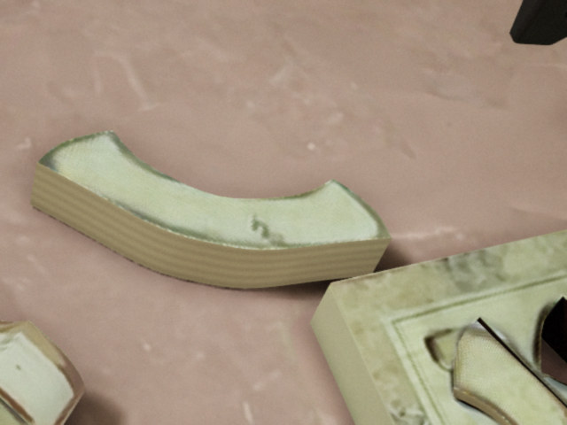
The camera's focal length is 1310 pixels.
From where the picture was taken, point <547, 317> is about 37.3 centimetres away.
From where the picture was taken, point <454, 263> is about 36.1 centimetres away.
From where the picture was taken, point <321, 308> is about 35.3 centimetres away.
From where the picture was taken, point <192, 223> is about 34.7 centimetres away.
